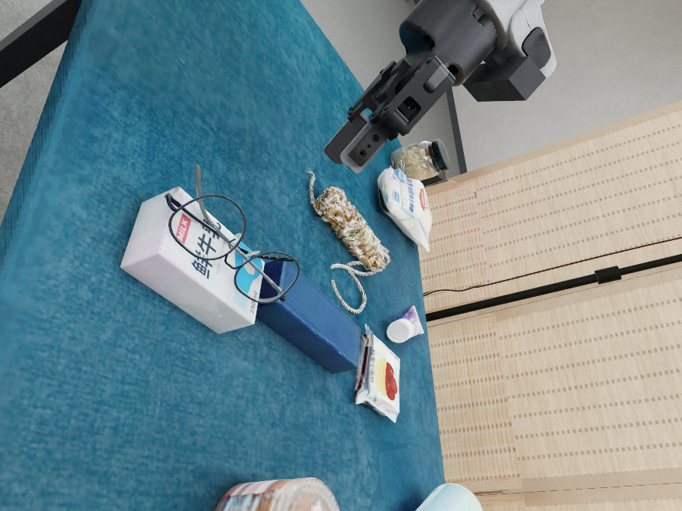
Q: Tell which is farther away: the metal eyeglasses at (269, 272) or the white bag at (396, 200).
A: The white bag.
Q: Which one is farther, camera-wise: the point at (538, 447) or the blue box at (270, 315)?
A: The point at (538, 447).
Q: what depth is the point at (621, 290) at
Use cm. No need to be exact.
A: Roughly 131cm.
